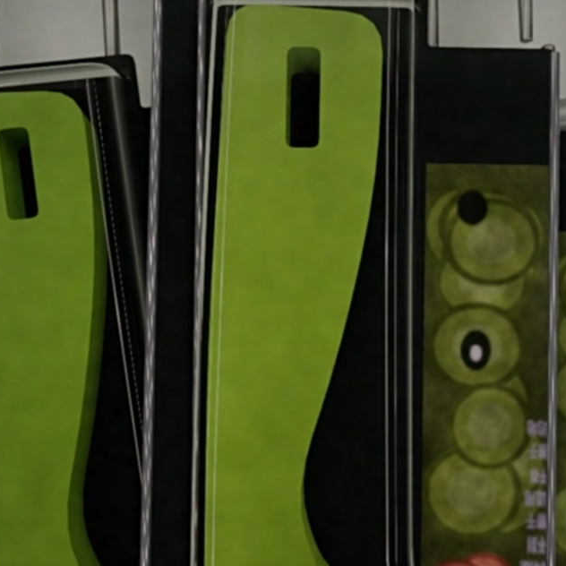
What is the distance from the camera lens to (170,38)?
0.15m

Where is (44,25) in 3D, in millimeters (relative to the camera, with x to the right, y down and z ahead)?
(-194, -210, 650)

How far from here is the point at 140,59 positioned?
0.64 m

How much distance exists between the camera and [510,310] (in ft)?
0.47

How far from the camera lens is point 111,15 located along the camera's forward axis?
0.17 metres

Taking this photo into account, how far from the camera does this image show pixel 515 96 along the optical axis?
0.481 feet

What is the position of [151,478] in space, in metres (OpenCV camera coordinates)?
(-0.025, 0.038, 0.143)

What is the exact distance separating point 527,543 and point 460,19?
56.4cm

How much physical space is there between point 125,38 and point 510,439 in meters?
0.58

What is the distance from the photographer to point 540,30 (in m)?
0.62

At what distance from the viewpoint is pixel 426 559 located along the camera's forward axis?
138mm

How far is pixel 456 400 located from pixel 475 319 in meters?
0.02

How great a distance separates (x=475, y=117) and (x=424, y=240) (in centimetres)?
2.6

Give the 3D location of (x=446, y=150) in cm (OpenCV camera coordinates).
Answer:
(3.2, -2.6, 14.6)

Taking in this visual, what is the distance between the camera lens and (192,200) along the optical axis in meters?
0.15

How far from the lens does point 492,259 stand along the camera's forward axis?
143 mm
